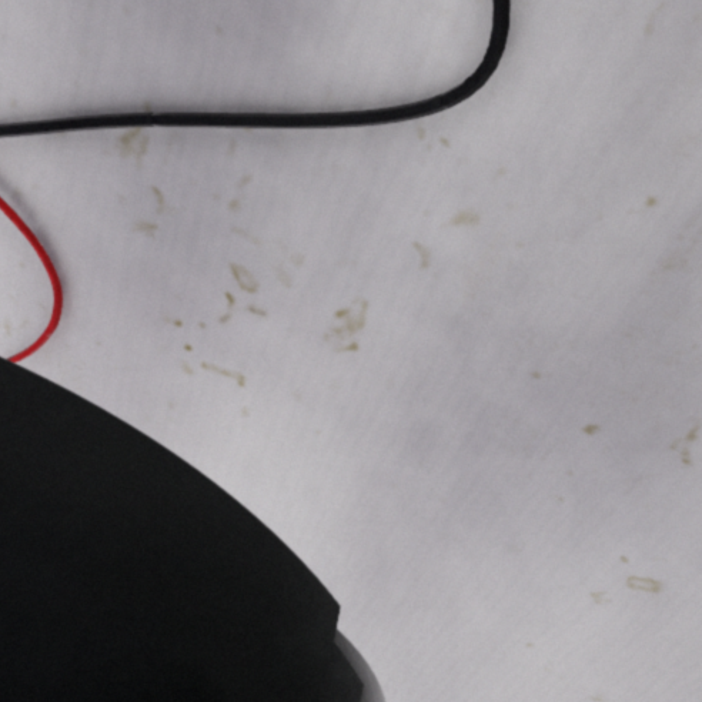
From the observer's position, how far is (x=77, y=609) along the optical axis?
65mm

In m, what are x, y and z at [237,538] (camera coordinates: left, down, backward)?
(0.008, 0.014, -0.077)

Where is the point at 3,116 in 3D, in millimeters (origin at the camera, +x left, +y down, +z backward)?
(95, -64, -295)

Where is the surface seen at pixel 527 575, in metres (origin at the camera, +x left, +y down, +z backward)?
(-0.058, 0.074, -0.332)

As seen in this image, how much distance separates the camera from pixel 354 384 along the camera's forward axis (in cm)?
30.9

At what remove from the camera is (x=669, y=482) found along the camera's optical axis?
28.8 cm

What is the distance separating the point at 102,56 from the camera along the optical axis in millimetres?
272

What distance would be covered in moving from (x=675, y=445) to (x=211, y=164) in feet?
0.48

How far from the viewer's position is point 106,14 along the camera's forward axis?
264 millimetres

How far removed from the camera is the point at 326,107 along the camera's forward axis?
25.7 cm

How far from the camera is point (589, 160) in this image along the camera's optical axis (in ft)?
0.79

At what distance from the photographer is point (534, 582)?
333 millimetres

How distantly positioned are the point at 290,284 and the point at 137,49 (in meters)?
0.07

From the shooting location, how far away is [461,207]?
26.0 centimetres
